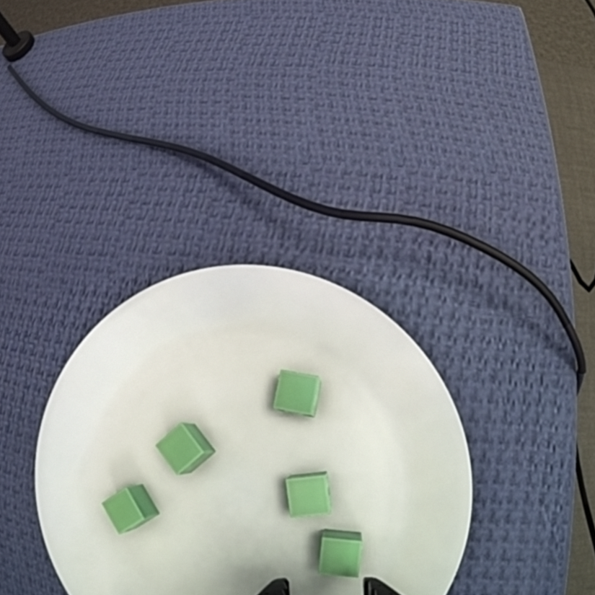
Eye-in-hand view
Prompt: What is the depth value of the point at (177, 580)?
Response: About 0.231 m

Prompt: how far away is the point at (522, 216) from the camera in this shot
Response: About 0.266 m

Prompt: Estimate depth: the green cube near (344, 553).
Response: About 0.207 m

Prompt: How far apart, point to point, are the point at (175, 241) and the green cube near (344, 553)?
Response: About 0.204 m

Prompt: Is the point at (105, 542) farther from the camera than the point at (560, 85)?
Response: No

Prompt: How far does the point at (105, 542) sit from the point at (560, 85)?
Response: About 1.432 m

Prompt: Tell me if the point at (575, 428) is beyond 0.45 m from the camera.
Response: No

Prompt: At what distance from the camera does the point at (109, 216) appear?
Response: About 0.303 m

